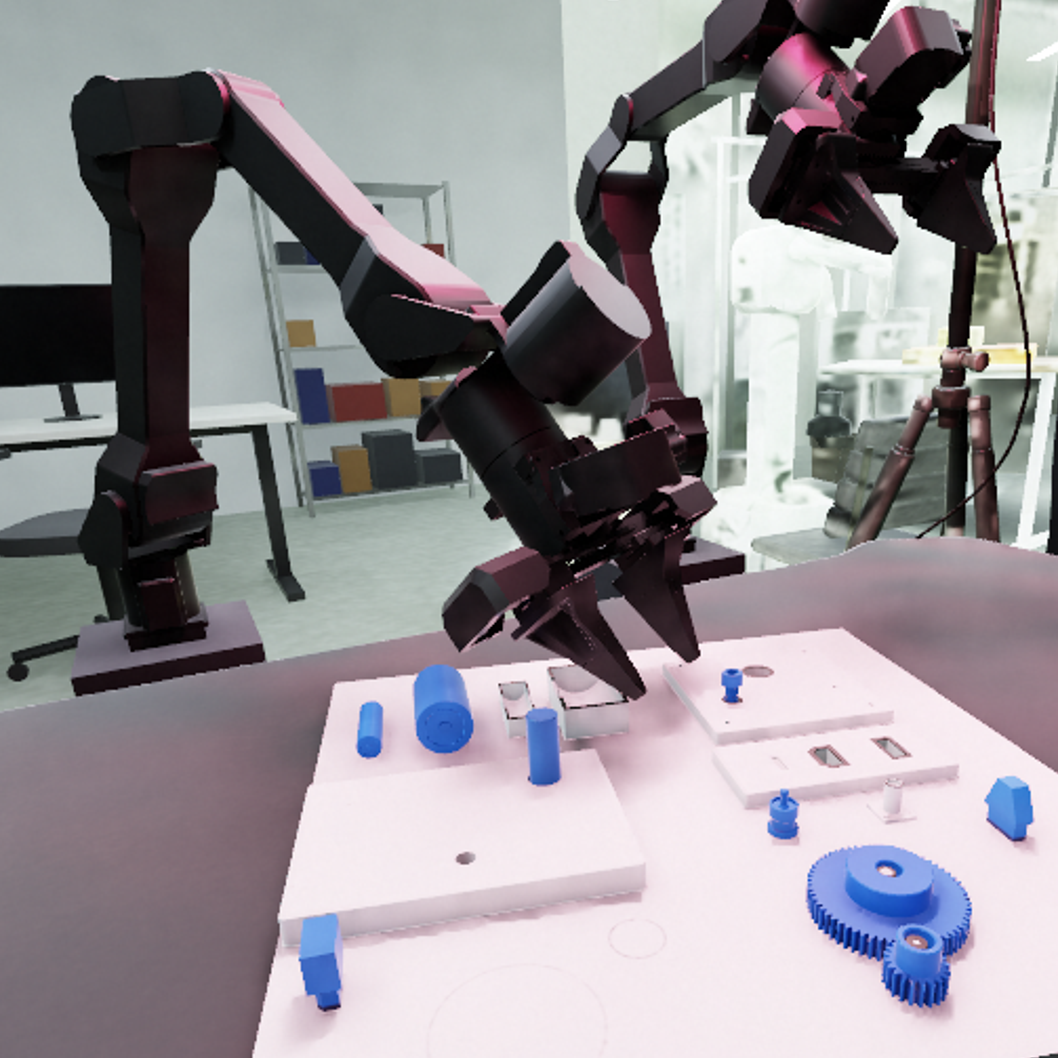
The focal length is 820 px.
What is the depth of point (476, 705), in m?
0.53
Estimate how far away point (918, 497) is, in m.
2.11
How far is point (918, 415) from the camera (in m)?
0.99
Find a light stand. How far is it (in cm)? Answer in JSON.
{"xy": [897, 463], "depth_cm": 101.2}
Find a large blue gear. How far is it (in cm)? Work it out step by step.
Location: (867, 924)
Endpoints: (807, 902), (971, 902)
Span in pixels = 971 - 807 = 164 px
Physical span ≈ 6.2 cm
Distance = focal length * physical span / span in pixels = 820 * 6.2 / 164 = 31.0 cm
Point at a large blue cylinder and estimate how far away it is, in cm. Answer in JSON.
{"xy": [446, 703], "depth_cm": 46.3}
